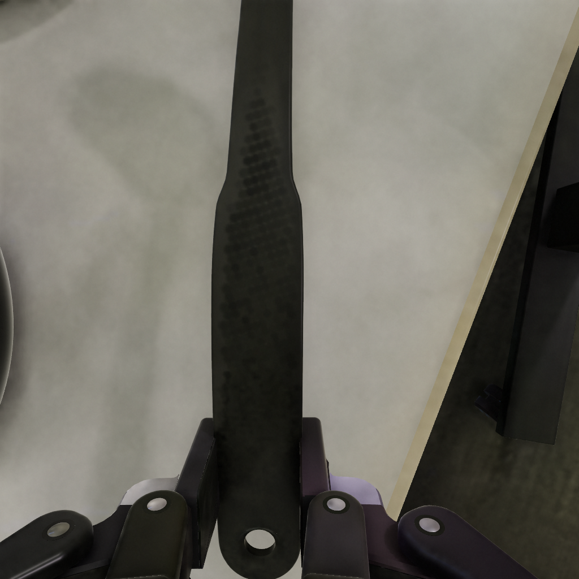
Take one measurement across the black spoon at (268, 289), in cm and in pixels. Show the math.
Real span ≈ 2.5 cm
Opposite edges: (211, 289), (303, 289)
Span in pixels = 303 - 211 = 92 px
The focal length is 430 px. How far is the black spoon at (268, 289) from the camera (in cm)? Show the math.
Depth = focal length × real span / span in pixels = 430 × 2.5 / 92 = 11.7 cm
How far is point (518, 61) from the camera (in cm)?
20.9
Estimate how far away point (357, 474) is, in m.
0.210
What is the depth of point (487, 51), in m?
0.208
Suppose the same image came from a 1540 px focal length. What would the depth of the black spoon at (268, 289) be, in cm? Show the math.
Depth = focal length × real span / span in pixels = 1540 × 2.5 / 92 = 41.8 cm
